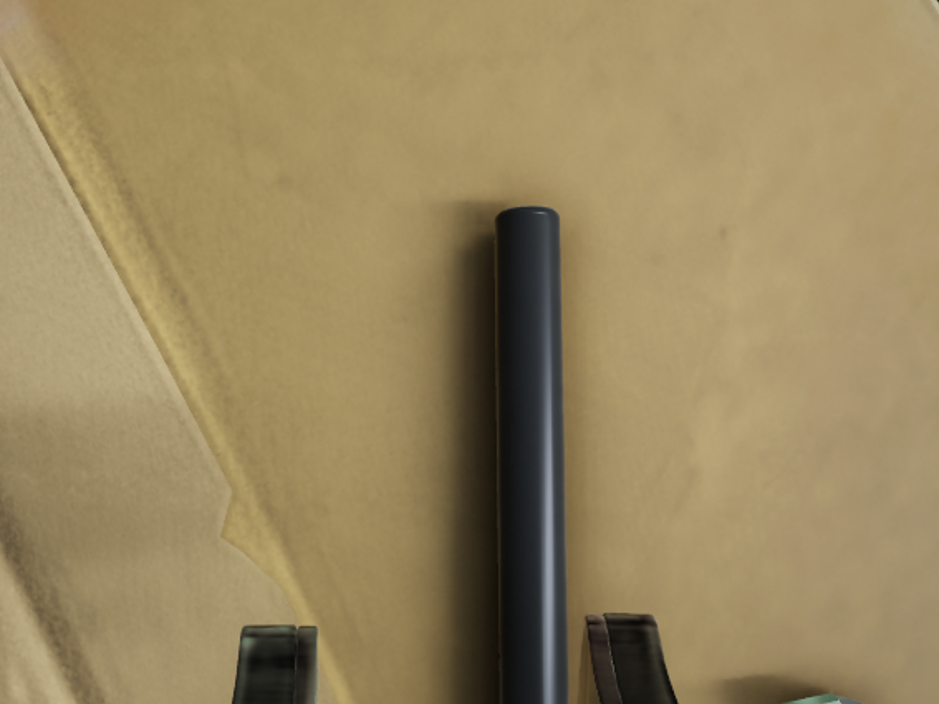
Can you confirm the jaws are lined up with pixel (484, 199) to within 0.6 in? Answer yes or no. no
how far is the hand from pixel (817, 202) at the finger tips
Answer in inches. Roughly is fine. Digits only. 4
How far the fingers are from pixel (413, 630) (inches)? Roughly is fine. Digits only. 2
Pixel (484, 199) — how far ahead of the fingertips along the approach axis (inches)? Roughly is fine. Digits only. 3
